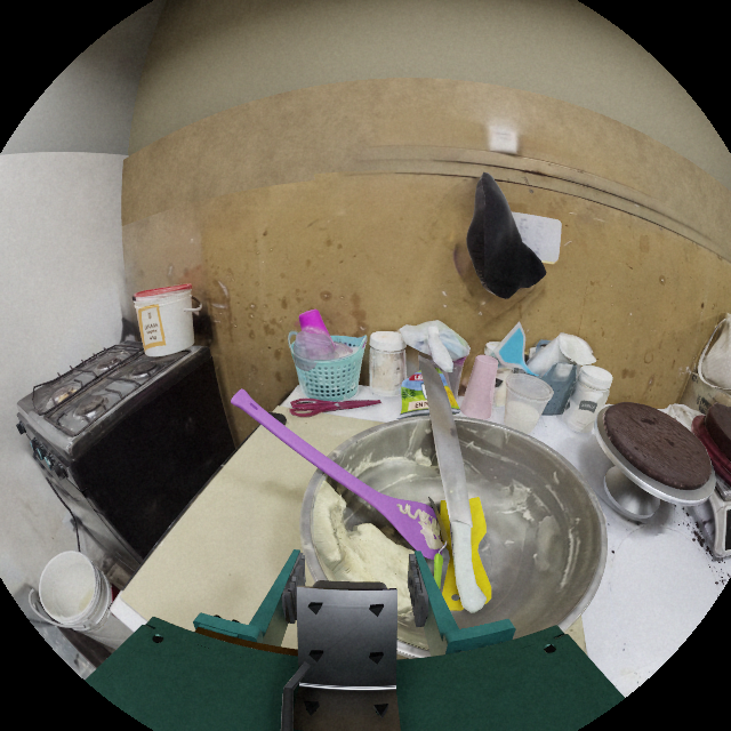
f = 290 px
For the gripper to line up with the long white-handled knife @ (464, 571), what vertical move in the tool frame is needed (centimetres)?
Jog 11.1 cm down.
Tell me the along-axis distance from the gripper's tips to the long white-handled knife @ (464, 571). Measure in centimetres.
13.5 cm forward.
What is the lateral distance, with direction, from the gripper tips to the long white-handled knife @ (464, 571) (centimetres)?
That's 12.2 cm to the right.
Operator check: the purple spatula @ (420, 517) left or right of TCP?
Should be right.
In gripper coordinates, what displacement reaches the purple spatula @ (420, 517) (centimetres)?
It's 8.0 cm to the right, 6.6 cm down and 21.2 cm forward in the gripper's frame.
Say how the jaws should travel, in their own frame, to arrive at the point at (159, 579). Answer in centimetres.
Using the gripper's own axes, the move from the fingertips to the point at (159, 579) is 27.4 cm to the left, 15.8 cm down and 11.5 cm forward.
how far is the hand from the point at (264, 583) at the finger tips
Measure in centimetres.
Roughly 24.1 cm.
